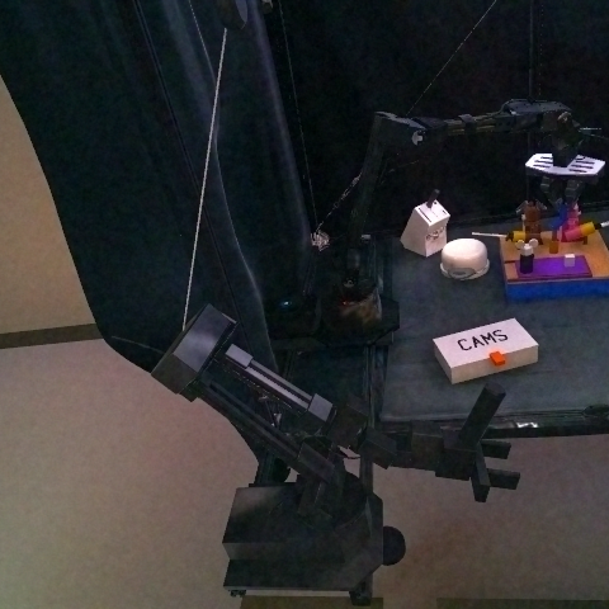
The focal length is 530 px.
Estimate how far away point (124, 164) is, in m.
0.62
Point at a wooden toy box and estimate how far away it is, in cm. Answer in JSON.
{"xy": [556, 263], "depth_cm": 113.9}
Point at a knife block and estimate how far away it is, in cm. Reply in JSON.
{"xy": [424, 223], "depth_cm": 132.1}
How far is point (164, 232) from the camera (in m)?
0.68
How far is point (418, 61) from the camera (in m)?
1.27
